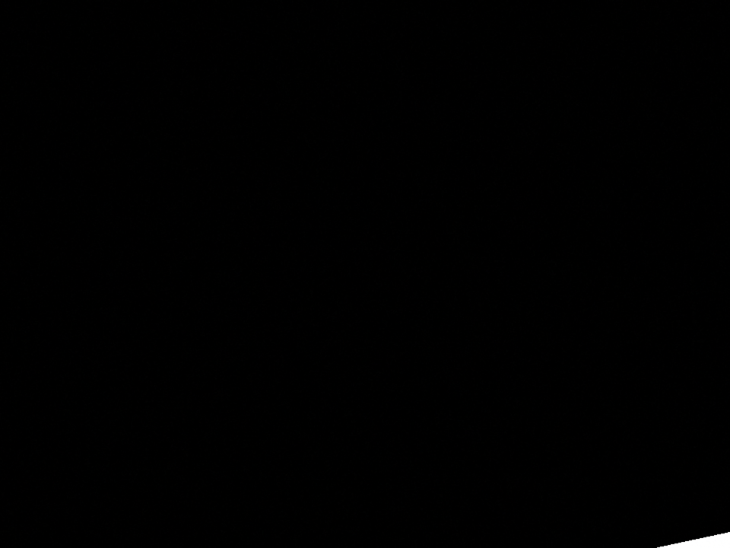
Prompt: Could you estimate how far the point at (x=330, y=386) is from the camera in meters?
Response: 2.73 metres, roughly.

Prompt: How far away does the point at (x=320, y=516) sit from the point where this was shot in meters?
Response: That's 2.79 metres.

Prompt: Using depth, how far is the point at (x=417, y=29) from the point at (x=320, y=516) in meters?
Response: Around 1.16 metres.

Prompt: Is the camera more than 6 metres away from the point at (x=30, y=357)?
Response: No

